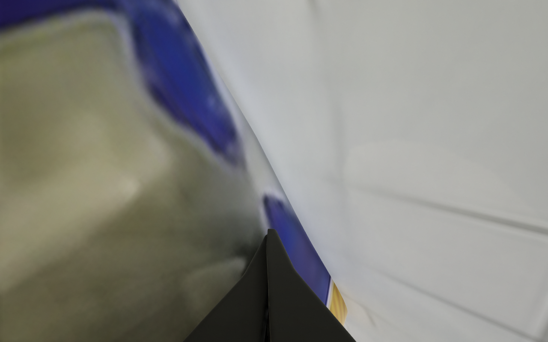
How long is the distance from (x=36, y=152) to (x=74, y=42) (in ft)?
0.097

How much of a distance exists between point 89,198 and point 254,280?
0.157 feet

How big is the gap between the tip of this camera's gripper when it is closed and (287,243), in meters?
0.019

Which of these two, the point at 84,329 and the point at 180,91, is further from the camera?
the point at 180,91

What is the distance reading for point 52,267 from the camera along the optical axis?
63 millimetres

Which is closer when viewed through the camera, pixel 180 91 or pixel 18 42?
pixel 18 42

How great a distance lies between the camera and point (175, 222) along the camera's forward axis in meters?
0.086

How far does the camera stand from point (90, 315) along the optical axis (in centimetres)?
6.8

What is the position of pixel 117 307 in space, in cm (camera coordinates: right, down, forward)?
(-4.2, 3.7, 7.3)

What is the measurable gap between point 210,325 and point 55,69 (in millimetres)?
70

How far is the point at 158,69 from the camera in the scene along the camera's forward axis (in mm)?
87

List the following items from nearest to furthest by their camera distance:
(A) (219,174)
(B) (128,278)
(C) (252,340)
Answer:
1. (C) (252,340)
2. (B) (128,278)
3. (A) (219,174)

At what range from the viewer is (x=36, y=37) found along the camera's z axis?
0.063 m

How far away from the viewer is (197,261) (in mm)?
91

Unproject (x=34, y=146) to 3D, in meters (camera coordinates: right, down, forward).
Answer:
(-0.054, -0.006, 0.061)

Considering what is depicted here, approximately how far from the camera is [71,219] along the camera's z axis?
66mm

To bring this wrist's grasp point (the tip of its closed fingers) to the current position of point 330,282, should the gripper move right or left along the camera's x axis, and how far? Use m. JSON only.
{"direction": "right", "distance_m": 0.034}

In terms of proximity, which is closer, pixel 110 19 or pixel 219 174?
pixel 110 19

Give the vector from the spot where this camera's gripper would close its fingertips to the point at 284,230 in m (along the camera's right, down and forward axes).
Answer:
(0.006, -0.001, 0.016)

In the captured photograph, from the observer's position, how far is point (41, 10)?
0.065m

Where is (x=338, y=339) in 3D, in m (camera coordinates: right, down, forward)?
(0.012, 0.031, 0.049)

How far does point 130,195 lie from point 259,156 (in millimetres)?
61

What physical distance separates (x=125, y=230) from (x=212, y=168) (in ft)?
0.118

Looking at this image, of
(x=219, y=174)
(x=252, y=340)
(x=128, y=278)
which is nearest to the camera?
(x=252, y=340)

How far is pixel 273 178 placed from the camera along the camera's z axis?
0.433 feet

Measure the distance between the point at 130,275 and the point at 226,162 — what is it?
0.050 meters

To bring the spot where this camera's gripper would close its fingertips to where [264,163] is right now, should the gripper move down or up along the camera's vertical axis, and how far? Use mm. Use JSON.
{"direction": "up", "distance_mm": 34}
